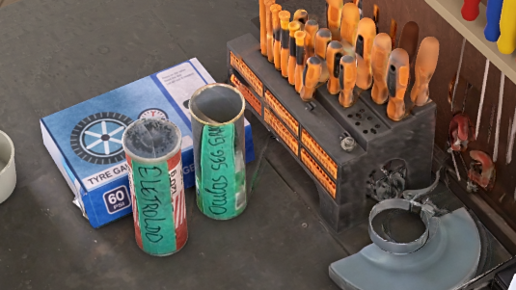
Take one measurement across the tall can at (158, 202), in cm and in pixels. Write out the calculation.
Physical size ≈ 6.5 cm
Edge pixels: (132, 206), (185, 199)
Size in the image = √((185 - 132)² + (206 - 199)²) = 53 px
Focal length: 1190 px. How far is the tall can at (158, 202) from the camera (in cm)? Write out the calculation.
Distance = focal length × physical size / size in the image = 1190 × 6.5 / 53 = 145.9 cm
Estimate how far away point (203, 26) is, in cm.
179.9
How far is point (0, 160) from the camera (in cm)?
162.4
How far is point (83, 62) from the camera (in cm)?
176.0
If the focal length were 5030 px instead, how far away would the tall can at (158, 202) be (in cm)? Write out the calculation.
Distance = focal length × physical size / size in the image = 5030 × 6.5 / 53 = 616.9 cm
